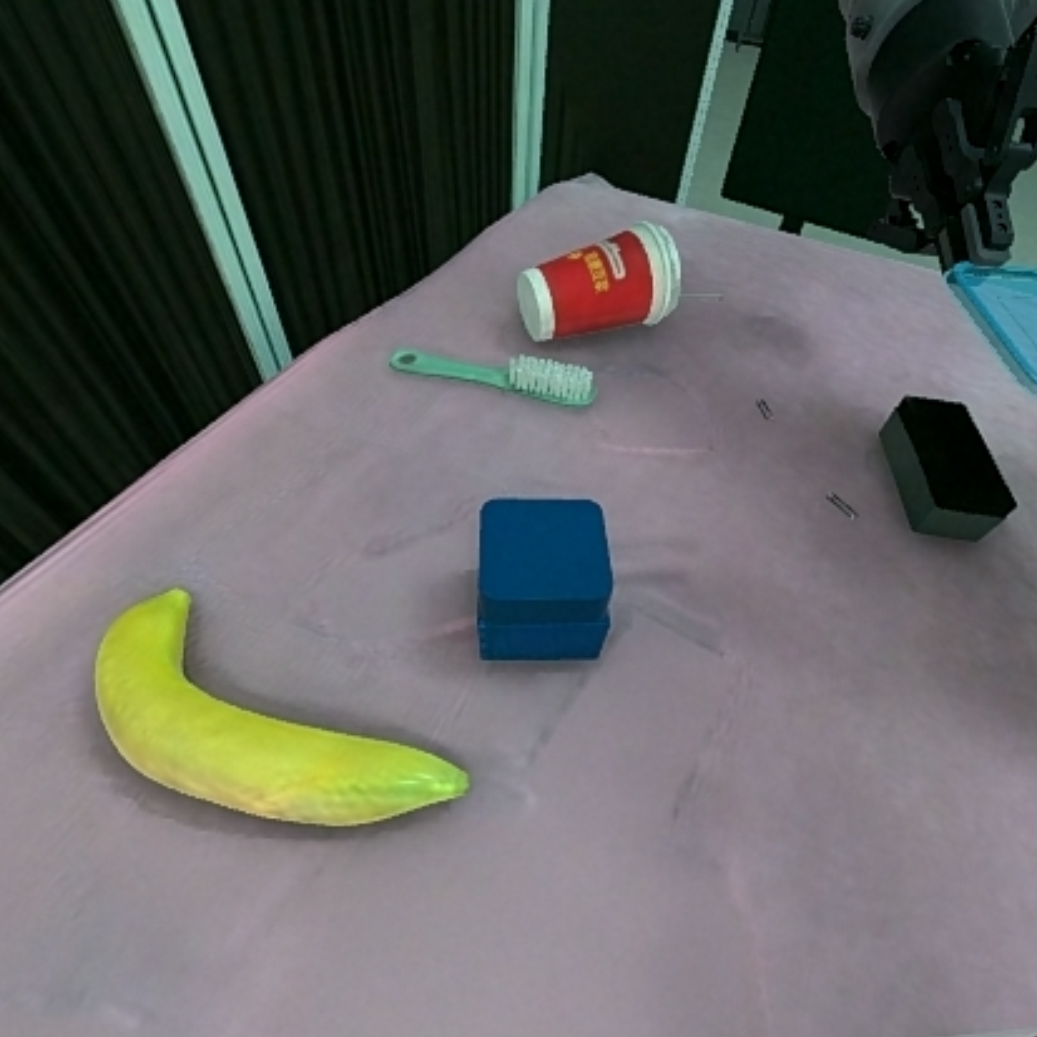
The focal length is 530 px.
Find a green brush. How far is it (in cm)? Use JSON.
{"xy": [515, 377], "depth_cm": 42.9}
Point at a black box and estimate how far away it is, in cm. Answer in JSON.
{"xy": [925, 438], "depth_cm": 37.1}
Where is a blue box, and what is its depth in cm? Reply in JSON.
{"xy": [568, 581], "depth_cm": 24.6}
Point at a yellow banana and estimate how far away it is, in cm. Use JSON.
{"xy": [207, 754], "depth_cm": 20.7}
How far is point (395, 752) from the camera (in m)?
0.22
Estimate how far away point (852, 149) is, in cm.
107.6
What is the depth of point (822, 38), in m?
0.99
